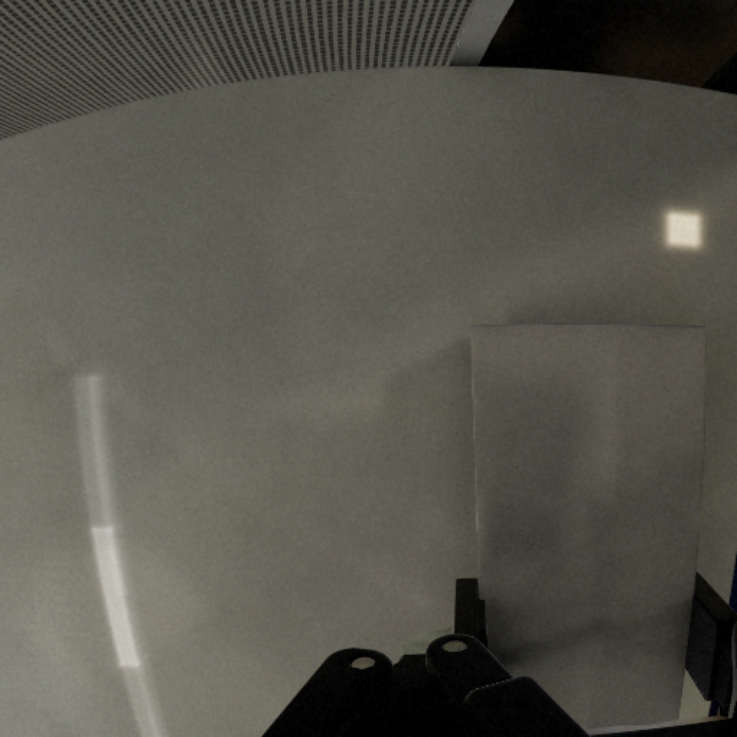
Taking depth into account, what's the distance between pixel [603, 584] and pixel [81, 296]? Roughly 20.6 centimeters.
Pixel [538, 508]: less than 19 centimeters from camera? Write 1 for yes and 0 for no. 1
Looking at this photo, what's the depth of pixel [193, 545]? Looks like 21.7 centimeters.
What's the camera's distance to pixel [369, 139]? Roughly 20.1 centimeters.
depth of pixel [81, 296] Close to 21.9 centimeters.
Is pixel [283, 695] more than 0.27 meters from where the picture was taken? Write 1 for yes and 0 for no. 0
